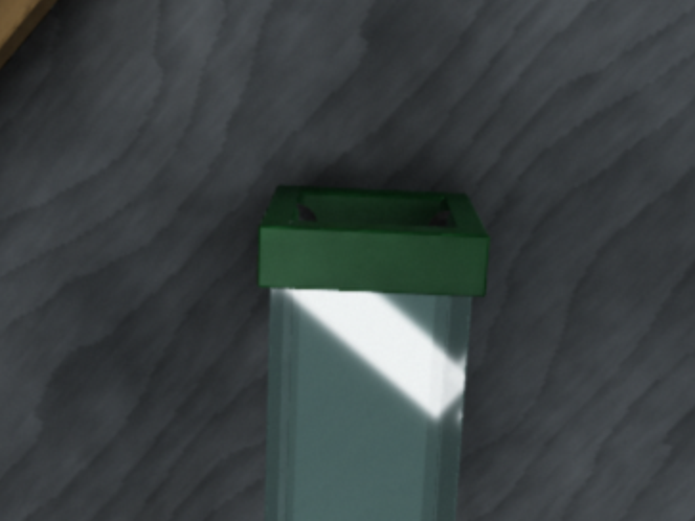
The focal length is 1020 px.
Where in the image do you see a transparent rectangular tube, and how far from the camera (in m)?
(412, 261), 0.102 m

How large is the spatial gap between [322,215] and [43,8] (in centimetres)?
4.1

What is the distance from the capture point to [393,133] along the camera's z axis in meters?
0.122

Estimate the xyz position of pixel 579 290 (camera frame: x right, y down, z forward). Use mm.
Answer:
(29, 4, 127)

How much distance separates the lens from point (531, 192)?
124 mm

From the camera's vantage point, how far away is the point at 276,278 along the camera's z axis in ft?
0.337

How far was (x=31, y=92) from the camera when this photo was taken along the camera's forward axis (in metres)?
0.122

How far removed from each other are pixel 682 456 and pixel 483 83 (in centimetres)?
5.5

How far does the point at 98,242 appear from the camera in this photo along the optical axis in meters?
0.126

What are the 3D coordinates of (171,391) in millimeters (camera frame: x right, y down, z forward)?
(-23, 17, 131)

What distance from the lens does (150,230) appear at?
0.412 ft

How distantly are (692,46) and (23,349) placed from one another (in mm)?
90

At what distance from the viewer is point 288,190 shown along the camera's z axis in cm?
12.0

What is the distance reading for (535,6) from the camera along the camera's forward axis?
11.8cm

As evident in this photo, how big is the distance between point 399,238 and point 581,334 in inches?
1.49
